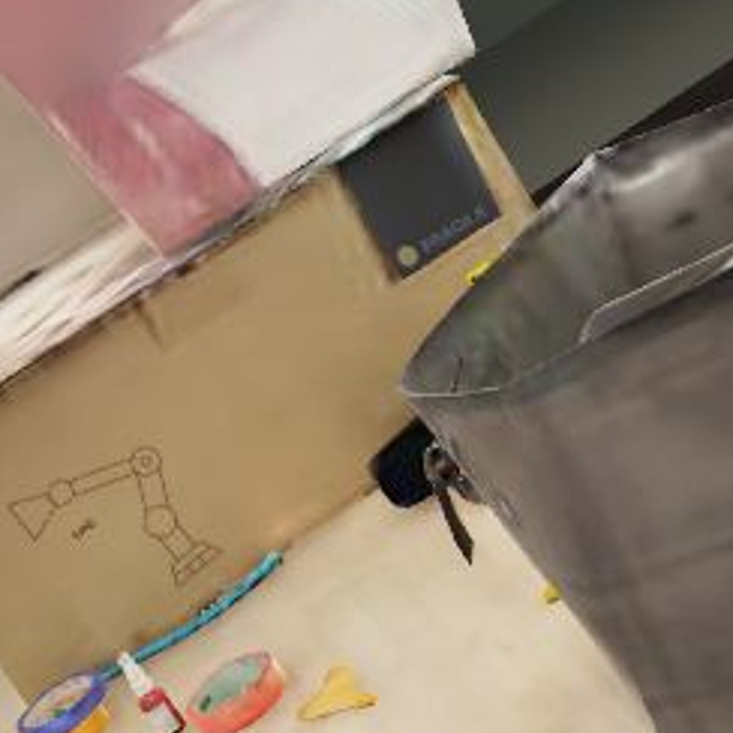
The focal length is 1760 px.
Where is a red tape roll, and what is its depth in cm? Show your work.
Position in the image: (244, 674)
Edge pixels: (194, 723), (278, 667)
Apparent span = √((278 − 194)² + (723 − 667)²) = 101 px
Physical span ≈ 9.0 cm
Distance = focal length × physical span / apparent span = 1760 × 9.0 / 101 = 156.8 cm
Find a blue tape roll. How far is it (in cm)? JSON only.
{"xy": [43, 710], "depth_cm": 179.2}
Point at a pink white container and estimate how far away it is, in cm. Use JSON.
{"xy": [184, 10], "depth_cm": 186.5}
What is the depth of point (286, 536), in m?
1.898
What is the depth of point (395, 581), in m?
1.672
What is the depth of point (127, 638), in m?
1.866
